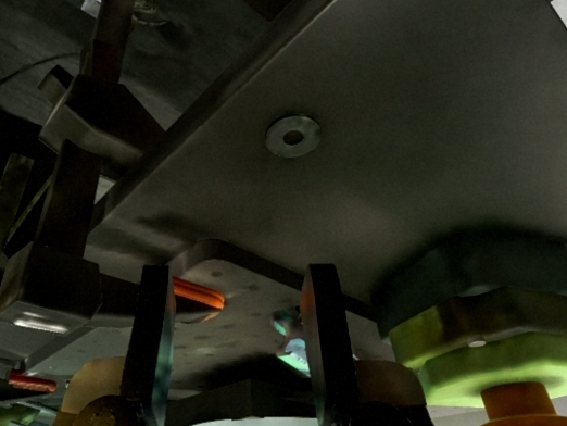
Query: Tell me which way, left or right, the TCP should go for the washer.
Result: With respect to the fingers, the washer is located on the right.
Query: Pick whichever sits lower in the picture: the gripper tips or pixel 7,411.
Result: In the picture, pixel 7,411 appears lower than the gripper tips.
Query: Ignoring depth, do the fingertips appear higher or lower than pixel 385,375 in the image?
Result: The fingertips are higher in the image.
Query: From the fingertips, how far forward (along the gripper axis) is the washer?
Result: The washer lies ahead of the gripper tips, along the gripper axis, by 5.1 centimetres.
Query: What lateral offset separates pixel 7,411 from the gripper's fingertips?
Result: Laterally, pixel 7,411 lies away from the gripper tips by 23.0 centimetres left.
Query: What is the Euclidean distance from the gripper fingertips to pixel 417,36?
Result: From the fingertips, the distance to pixel 417,36 comes to 8.5 centimetres.
